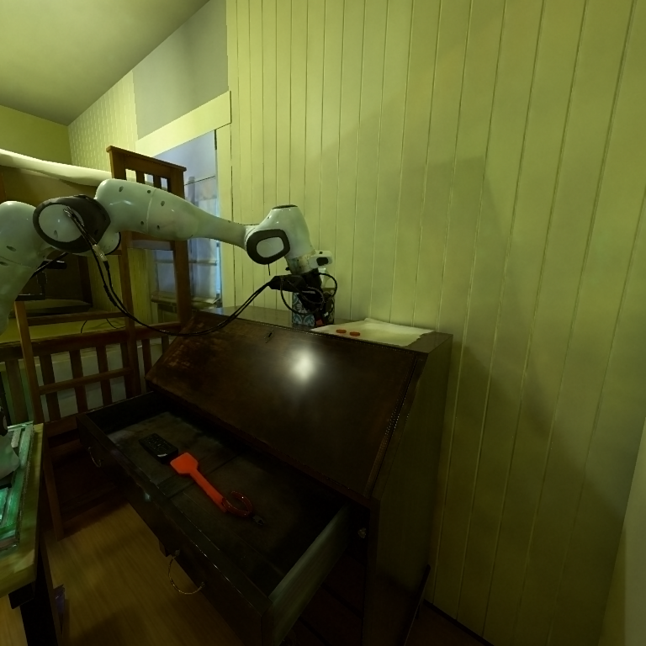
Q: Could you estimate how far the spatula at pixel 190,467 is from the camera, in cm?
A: Around 79.3 cm
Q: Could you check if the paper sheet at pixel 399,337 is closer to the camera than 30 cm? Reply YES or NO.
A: NO
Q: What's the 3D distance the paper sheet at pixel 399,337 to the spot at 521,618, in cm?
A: Around 100.3 cm
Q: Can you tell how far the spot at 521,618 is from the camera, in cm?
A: Around 92.0 cm
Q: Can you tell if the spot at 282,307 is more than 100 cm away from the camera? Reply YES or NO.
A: YES
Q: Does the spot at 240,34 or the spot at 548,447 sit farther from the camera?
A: The spot at 240,34
